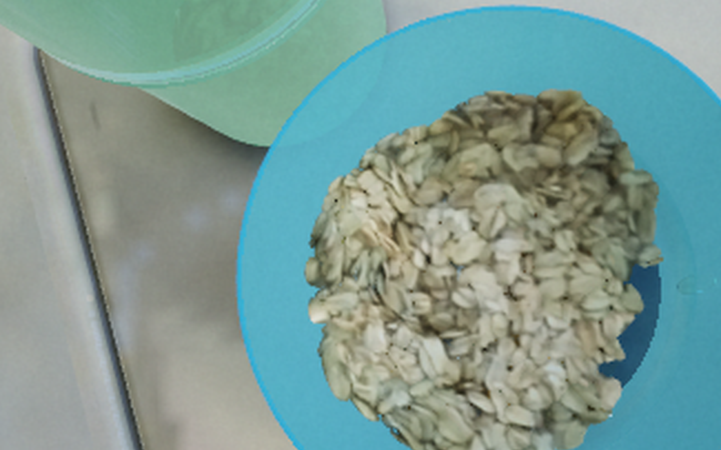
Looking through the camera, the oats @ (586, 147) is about 206 mm away.
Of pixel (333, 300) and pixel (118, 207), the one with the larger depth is pixel (118, 207).
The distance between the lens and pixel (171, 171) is 248 mm.
